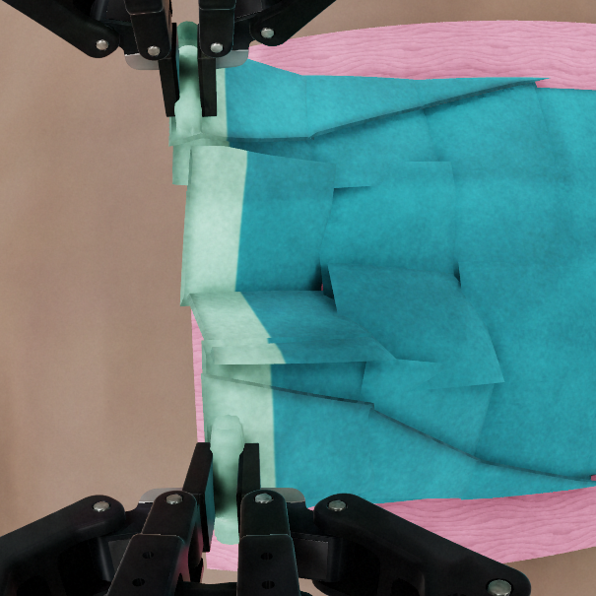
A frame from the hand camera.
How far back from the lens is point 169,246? 40.0cm
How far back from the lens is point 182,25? 18.3cm
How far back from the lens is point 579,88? 25.9cm
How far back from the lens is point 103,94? 43.4cm
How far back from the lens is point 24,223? 43.2cm
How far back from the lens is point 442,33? 27.9cm
